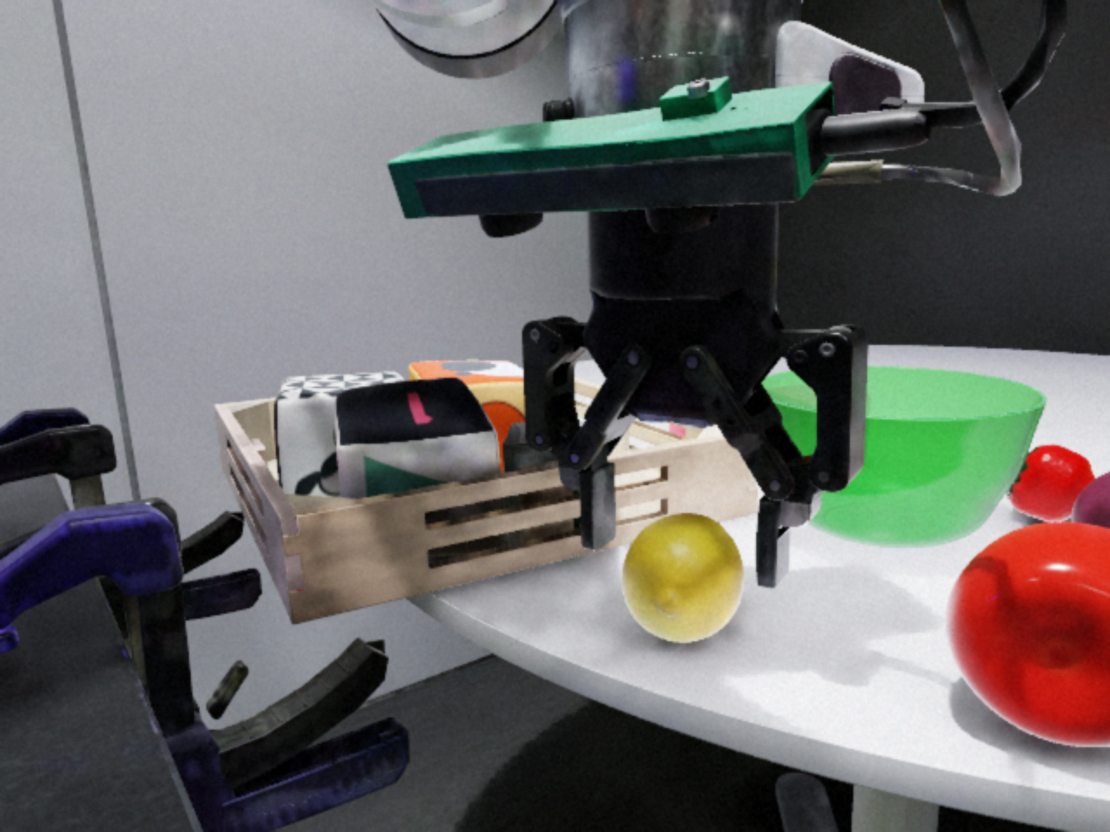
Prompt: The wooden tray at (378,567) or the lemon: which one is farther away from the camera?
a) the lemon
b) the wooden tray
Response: b)

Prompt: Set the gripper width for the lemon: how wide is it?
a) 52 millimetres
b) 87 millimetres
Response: a)

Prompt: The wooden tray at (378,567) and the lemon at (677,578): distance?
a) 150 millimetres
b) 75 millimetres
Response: a)

